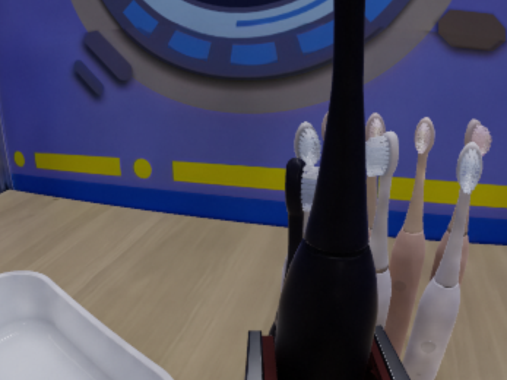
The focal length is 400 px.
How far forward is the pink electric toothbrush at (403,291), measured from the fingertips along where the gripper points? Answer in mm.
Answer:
About 132mm, forward only.
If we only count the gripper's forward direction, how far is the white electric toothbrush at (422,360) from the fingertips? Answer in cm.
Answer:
7.3cm ahead.
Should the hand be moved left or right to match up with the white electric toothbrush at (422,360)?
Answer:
I'm going with right.
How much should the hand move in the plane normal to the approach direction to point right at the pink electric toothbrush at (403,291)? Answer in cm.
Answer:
Move the gripper 9.1cm to the right and 7.2cm down.
